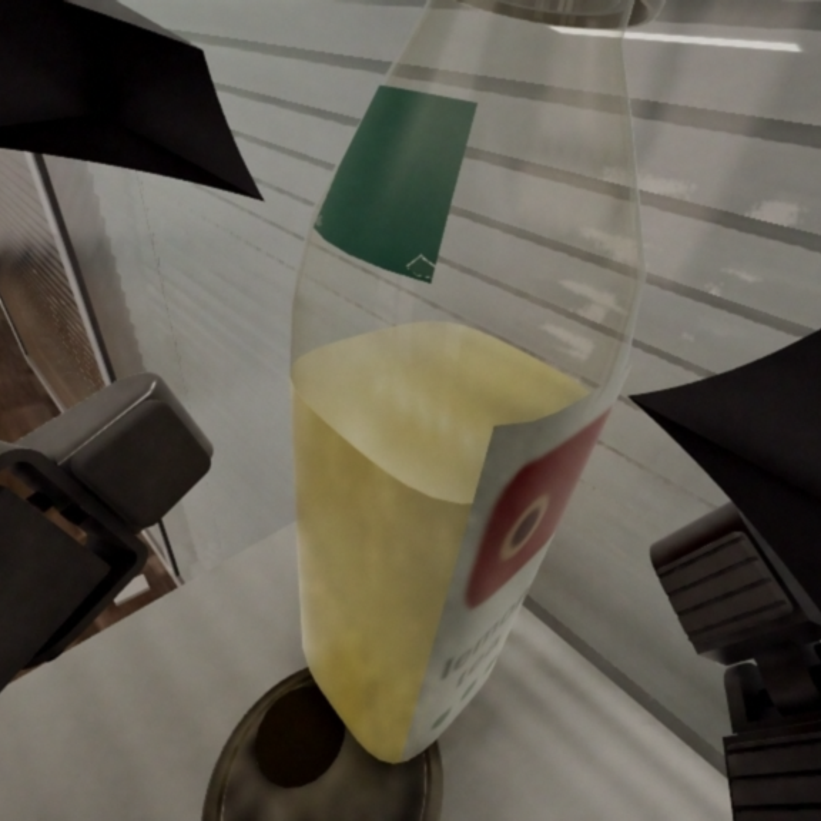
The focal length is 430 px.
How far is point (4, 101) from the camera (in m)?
0.012
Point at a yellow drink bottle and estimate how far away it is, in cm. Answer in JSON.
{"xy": [455, 174], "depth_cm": 5.2}
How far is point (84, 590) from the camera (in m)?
0.075
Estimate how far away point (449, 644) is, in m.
0.093
